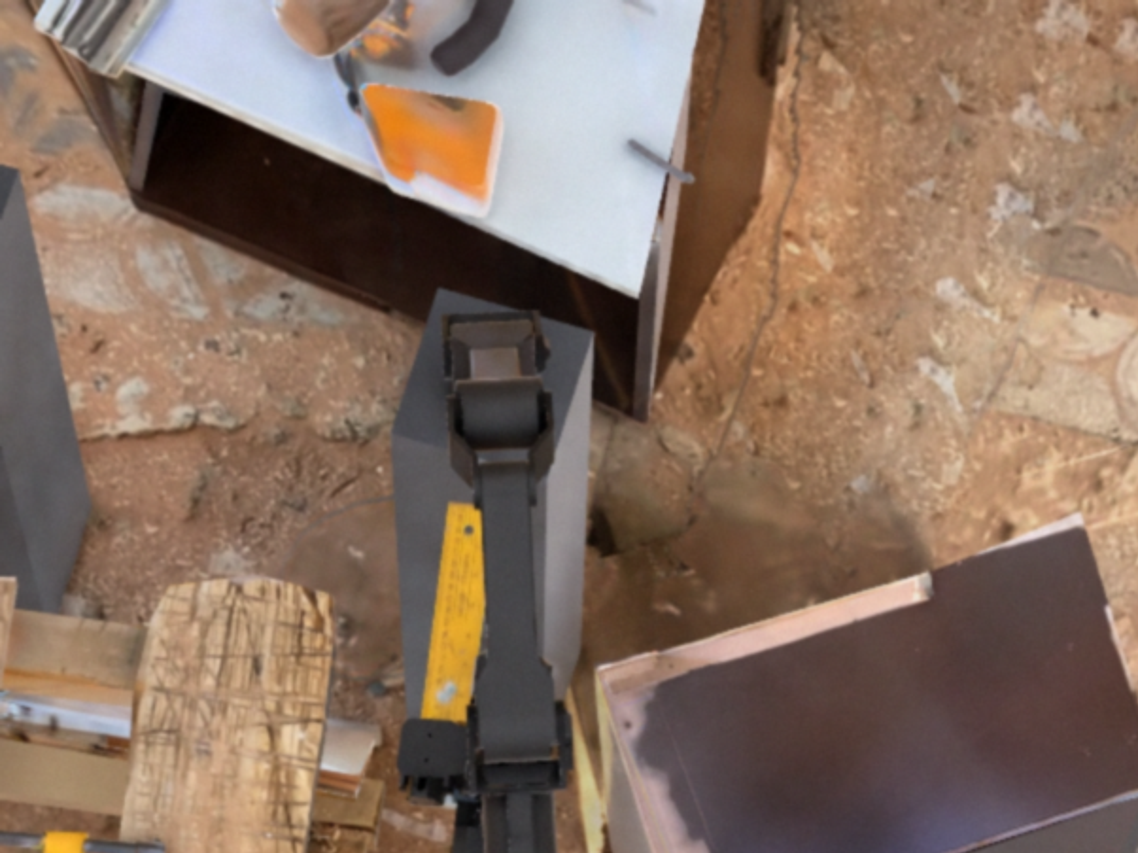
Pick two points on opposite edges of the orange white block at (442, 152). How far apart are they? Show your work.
Actual size ~ 11.8 cm
Endpoints: (372, 141), (497, 161)
Size in pixels = sqrt((497 - 372)**2 + (161 - 141)**2) = 127 px
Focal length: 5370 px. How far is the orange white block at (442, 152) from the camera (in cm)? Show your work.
Distance from the camera = focal length * actual size / size in pixels = 5370 * 11.8 / 127 = 498.9 cm
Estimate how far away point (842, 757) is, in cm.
483.3
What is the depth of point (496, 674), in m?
4.141
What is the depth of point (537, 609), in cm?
492.1
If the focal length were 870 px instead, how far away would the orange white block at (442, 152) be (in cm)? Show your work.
Distance from the camera = focal length * actual size / size in pixels = 870 * 11.8 / 127 = 80.8 cm
